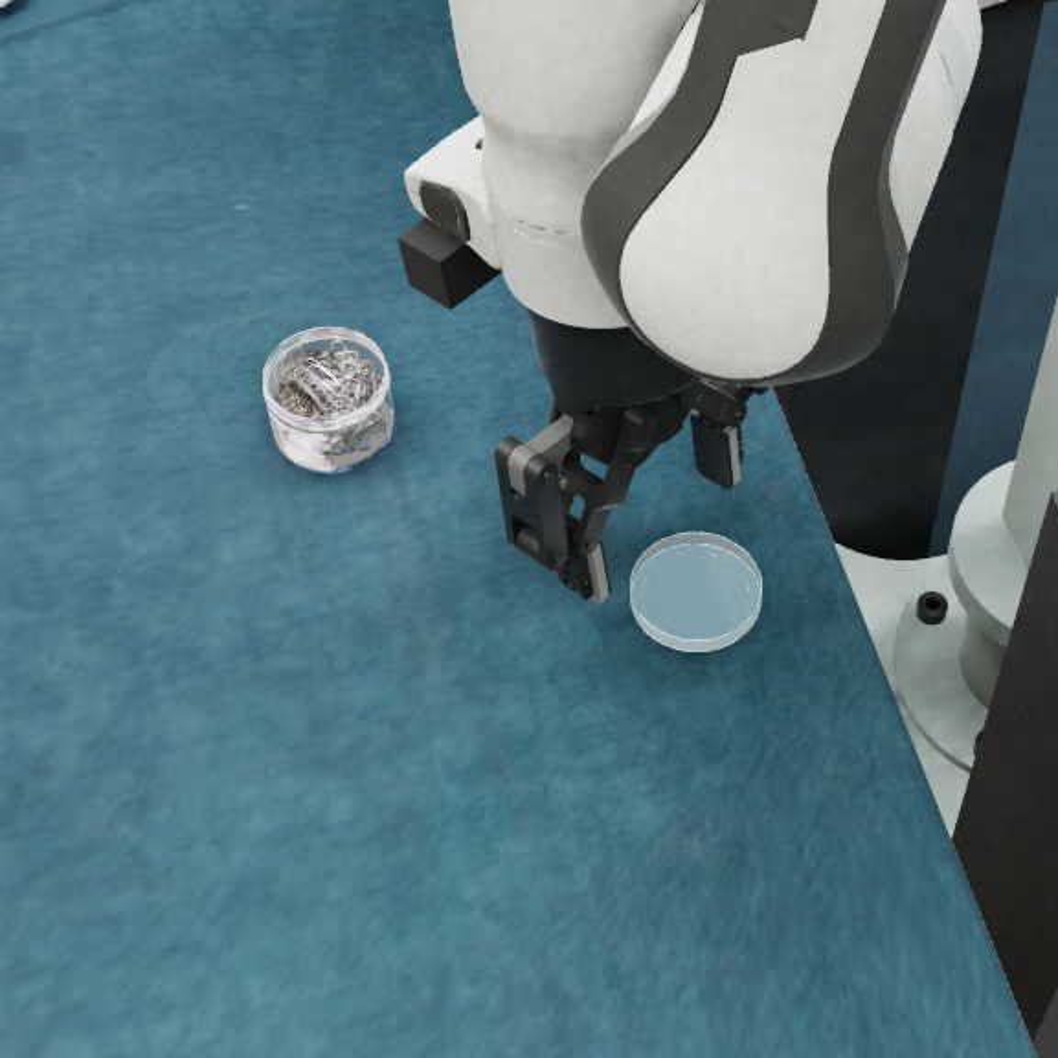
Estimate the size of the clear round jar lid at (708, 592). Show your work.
Physical span ≈ 6.0 cm
Edge pixels: (630, 592), (762, 592)
Span in the image = 762 - 630 = 132 px
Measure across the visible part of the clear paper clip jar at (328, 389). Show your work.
Physical span ≈ 7.0 cm
Edge pixels: (313, 328), (348, 470)
Span in the image = √((348 - 313)² + (470 - 328)²) = 146 px
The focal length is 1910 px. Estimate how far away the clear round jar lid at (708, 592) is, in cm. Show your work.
Depth = focal length · physical span / span in the image = 1910 · 6.0 / 132 = 86.8 cm
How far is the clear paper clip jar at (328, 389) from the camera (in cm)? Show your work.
Depth = focal length · physical span / span in the image = 1910 · 7.0 / 146 = 91.6 cm
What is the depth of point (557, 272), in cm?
69.4
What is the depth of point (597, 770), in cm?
81.8
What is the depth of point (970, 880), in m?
1.184
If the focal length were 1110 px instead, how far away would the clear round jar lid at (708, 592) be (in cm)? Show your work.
Depth = focal length · physical span / span in the image = 1110 · 6.0 / 132 = 50.5 cm
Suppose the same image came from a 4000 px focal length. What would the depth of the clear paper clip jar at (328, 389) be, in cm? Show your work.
Depth = focal length · physical span / span in the image = 4000 · 7.0 / 146 = 191.8 cm
